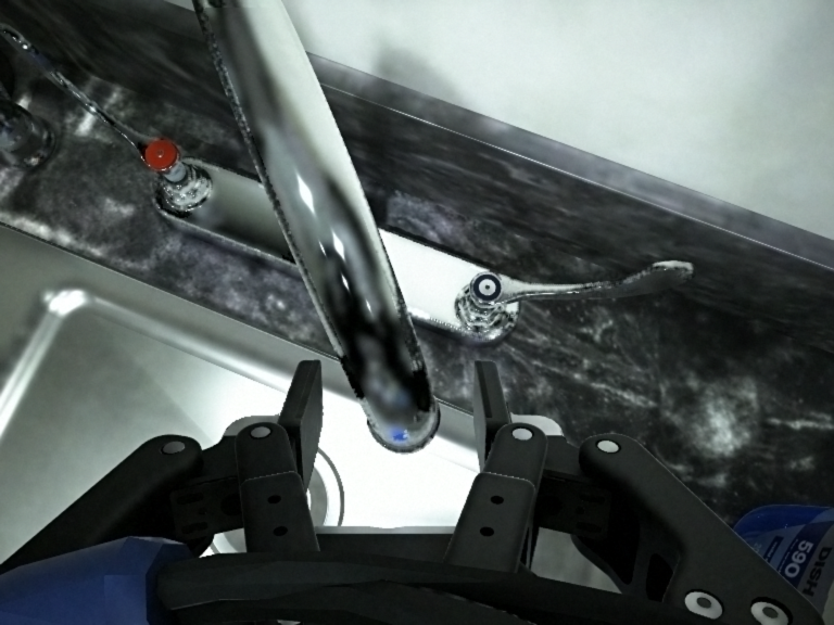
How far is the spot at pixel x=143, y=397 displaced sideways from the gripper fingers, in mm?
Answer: Left by 228 mm
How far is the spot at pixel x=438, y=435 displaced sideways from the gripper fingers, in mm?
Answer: Right by 23 mm
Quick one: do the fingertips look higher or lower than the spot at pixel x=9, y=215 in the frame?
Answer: Lower
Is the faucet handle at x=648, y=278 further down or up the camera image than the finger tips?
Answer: Up
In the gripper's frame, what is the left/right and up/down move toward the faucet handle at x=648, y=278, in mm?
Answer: Right by 123 mm / down by 14 mm
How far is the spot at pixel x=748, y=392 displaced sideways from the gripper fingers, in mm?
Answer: Right by 215 mm
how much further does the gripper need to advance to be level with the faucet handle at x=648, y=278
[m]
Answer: 0.137 m
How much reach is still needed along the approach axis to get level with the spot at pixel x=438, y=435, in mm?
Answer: 287 mm
